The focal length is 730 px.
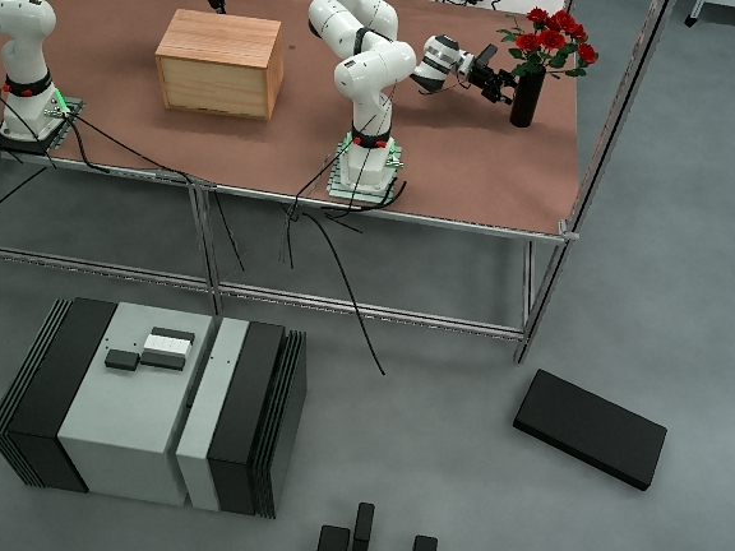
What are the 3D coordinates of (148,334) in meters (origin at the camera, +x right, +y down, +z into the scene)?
(-0.667, 0.181, 2.259)

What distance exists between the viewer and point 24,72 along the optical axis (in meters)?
2.188

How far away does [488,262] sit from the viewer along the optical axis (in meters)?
3.084

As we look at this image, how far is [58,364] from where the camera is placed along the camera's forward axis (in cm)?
221.8

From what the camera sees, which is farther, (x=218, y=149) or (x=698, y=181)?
(x=698, y=181)

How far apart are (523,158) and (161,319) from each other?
1.277 meters

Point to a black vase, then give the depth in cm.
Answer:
[518, 111], 242.7 cm

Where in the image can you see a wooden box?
[204,64]

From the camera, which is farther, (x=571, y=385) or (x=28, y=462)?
(x=571, y=385)

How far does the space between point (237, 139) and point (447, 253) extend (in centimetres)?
111.6

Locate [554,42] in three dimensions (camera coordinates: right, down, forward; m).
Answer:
(0.565, -0.704, 2.182)

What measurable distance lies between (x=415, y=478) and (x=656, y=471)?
2.805 ft

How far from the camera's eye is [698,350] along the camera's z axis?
9.366 feet

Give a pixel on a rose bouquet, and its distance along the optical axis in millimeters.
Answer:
(551, 38), 2173 millimeters

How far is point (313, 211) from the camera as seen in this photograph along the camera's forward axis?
3.214 meters

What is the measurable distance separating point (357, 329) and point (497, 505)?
2.752ft

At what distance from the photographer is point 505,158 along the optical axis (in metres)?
2.372

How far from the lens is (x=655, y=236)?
3.233 meters

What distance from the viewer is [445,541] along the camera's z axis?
2.334m

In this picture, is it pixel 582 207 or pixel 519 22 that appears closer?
pixel 582 207
